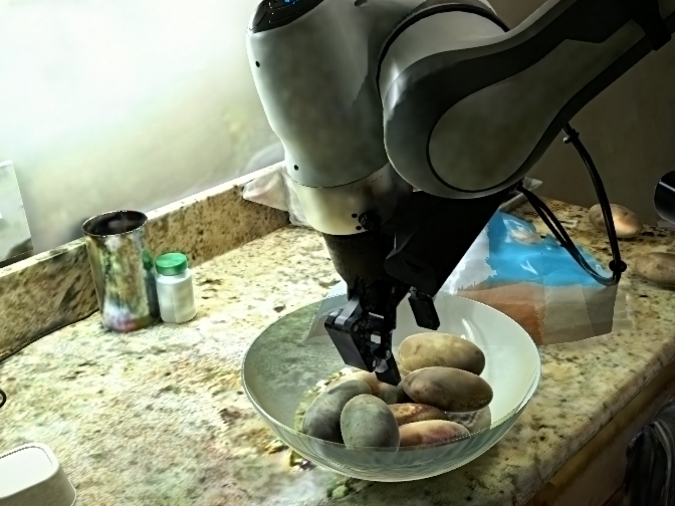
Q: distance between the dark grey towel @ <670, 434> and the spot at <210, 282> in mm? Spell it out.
Six hundred forty-seven millimetres

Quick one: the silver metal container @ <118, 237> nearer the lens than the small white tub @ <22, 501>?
No

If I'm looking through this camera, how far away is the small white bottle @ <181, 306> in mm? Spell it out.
One thousand one hundred thirty-four millimetres

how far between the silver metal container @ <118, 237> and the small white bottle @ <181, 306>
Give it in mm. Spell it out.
One hundred twenty-eight millimetres

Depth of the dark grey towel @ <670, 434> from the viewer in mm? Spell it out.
One thousand fifty-five millimetres

